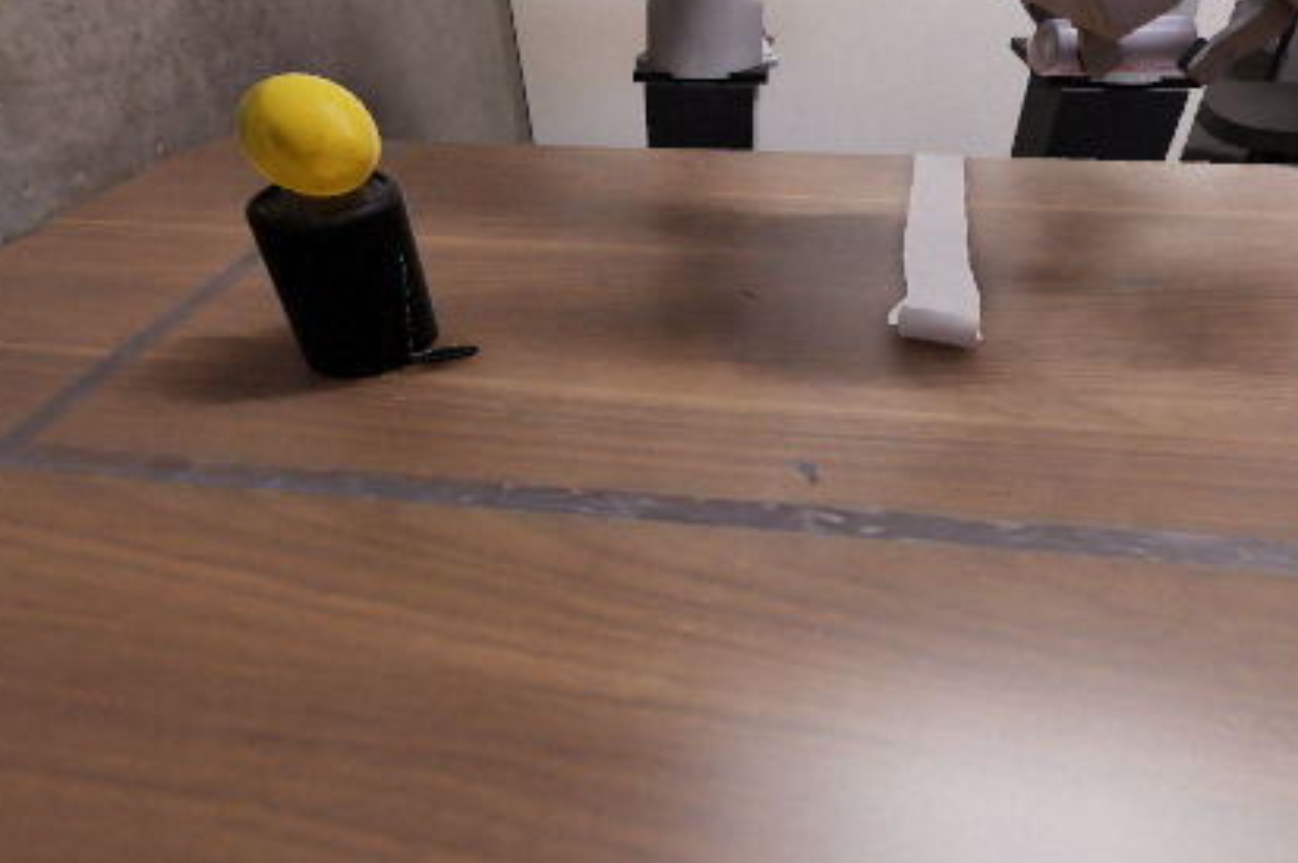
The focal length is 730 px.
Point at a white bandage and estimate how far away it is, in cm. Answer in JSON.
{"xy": [937, 228], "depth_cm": 56.4}
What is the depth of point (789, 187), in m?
0.638
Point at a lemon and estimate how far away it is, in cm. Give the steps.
Position in the image: (332, 140)
Edges: (266, 176), (349, 93)
Span in the image = √((349 − 266)² + (176 − 93)²) = 117 px
True span ≈ 5.9 cm
Distance from the camera = focal length × true span / span in the image = 730 × 5.9 / 117 = 36.8 cm
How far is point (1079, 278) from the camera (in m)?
0.497
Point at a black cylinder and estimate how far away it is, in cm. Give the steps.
Position in the image: (354, 294)
Edges: (283, 306), (418, 250)
Span in the image = √((418 − 283)² + (306 − 250)²) = 146 px
True span ≈ 7.8 cm
Distance from the camera = focal length × true span / span in the image = 730 × 7.8 / 146 = 39.0 cm
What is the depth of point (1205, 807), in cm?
22.9
